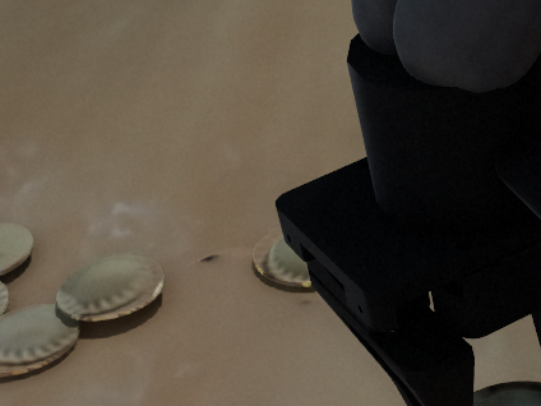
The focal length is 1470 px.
**Measured from the camera, is the spot at pixel column 457, row 344 farther than the spot at pixel column 8, row 367? (Y/N)**
N

**I'd like the distance from the camera to the spot at pixel column 83, row 319. Reply in plain English.**
Depth: 63.6 centimeters.

**Camera-to-spot at pixel column 513, row 198 range? Reply in plain English.**
I'd say 39.6 centimeters.

**What's the depth to the spot at pixel column 419, row 388? Reply in plain English.**
The spot at pixel column 419, row 388 sits about 40.4 centimeters away.

**need distance the spot at pixel column 513, row 198 to the spot at pixel column 419, row 388
Reply in plain English.**
Approximately 5.8 centimeters.

**Along the viewing direction, how far away is the spot at pixel column 433, row 267? Reply in plain English.**
It's 39.0 centimeters away.

